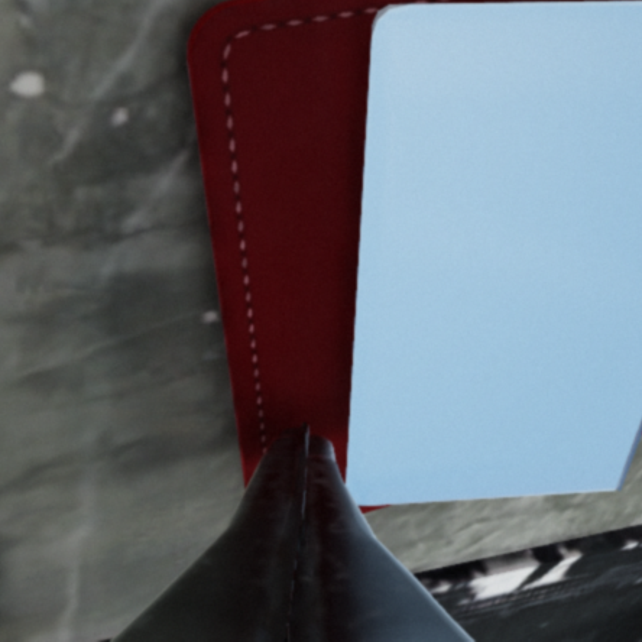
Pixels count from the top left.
[INFO] point (126,185) side relative to gripper (left/right): Left.
[INFO] fingertips nearer point (531,534) or point (185,354): Point (185,354).
[INFO] fingertips to point (126,185) along approach axis: 10 millimetres.
